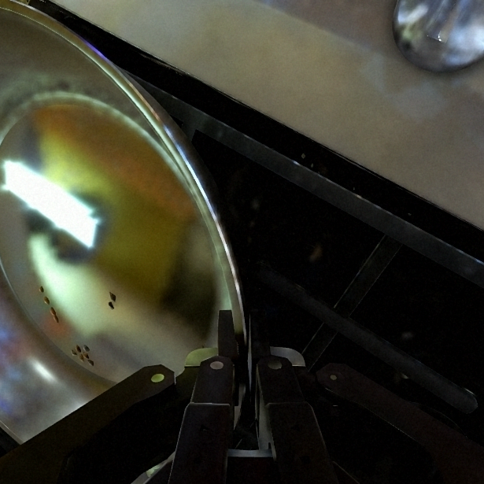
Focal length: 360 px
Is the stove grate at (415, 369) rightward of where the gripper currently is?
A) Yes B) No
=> A
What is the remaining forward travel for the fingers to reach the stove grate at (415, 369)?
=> 1.7cm.
